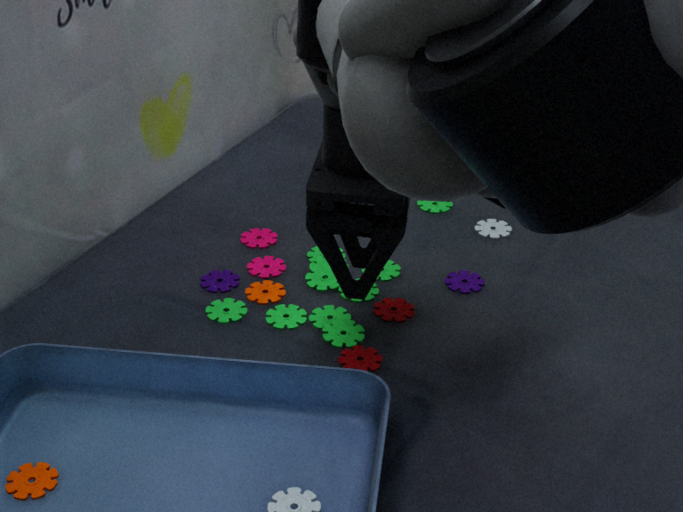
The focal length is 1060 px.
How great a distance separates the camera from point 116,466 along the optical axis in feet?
2.220

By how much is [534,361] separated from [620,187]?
1.596 feet

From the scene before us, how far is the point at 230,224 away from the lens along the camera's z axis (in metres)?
0.938

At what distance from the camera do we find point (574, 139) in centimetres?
29.6

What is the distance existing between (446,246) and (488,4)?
0.609 metres

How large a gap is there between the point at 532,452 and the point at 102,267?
0.390m

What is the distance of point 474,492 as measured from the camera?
0.662 metres

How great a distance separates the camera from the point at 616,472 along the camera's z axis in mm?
678

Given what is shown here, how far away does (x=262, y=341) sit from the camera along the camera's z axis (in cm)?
79.3

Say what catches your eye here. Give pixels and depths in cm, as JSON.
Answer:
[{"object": "purple snowflake block", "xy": [210, 281], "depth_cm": 85.8}, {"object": "green snowflake block", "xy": [337, 337], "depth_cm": 79.3}, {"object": "orange snowflake block", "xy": [40, 485], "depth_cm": 65.9}, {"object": "red snowflake block", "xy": [358, 351], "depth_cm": 78.0}, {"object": "white snowflake block", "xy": [482, 227], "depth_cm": 93.2}]

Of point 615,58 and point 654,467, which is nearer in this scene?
point 615,58

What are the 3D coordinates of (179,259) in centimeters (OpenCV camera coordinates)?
(-13.6, 0.3, 88.9)

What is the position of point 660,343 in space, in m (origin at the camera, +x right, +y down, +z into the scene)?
(0.239, 0.066, 0.794)

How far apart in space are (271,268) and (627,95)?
0.602 m

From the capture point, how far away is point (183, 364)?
28.21 inches

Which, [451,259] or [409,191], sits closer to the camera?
[409,191]

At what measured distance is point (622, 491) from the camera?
0.664 metres

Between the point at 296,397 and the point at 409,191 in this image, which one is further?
the point at 296,397
